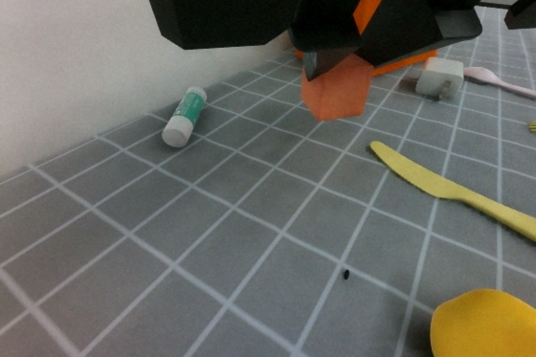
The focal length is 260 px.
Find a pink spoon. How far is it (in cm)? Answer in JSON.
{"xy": [483, 75], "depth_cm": 33.4}
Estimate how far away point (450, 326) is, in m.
0.097
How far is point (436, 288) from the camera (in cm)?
13.4
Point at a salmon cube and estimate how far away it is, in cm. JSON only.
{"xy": [326, 94], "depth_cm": 16.1}
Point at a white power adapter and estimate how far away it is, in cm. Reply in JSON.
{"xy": [432, 78], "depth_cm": 29.4}
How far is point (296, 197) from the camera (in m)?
0.178
